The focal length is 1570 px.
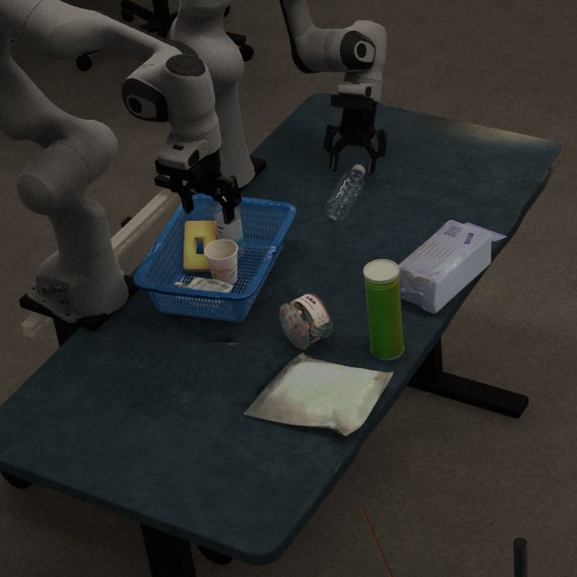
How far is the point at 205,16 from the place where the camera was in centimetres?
342.9

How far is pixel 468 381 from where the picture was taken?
13.488 ft

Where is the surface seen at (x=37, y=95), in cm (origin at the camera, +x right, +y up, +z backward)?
(-49.4, 38.0, -309.9)

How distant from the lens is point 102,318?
129.47 inches

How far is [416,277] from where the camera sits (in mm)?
3191

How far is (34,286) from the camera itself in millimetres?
3391

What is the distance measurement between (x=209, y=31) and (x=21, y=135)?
1.782 ft

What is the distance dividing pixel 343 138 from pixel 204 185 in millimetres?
684

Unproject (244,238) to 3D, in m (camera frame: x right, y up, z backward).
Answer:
(-0.097, 0.110, -3.465)

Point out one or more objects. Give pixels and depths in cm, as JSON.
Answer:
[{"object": "white plastic bag", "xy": [293, 393], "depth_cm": 301.0}, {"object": "blue plastic basket", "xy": [166, 294], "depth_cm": 320.2}, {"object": "green can", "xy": [383, 339], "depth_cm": 308.3}, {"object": "white paper cup", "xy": [223, 257], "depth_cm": 337.3}, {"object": "clear plastic bottle", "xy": [347, 182], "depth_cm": 352.9}]

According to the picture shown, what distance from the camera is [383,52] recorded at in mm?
3542

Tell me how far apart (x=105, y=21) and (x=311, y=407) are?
0.822 metres

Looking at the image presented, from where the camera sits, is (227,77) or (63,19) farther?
(227,77)

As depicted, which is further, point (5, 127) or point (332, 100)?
point (332, 100)

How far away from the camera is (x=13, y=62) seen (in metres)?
3.096

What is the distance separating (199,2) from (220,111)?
0.269m

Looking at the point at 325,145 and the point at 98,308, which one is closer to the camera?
the point at 98,308

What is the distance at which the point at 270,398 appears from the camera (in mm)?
3021
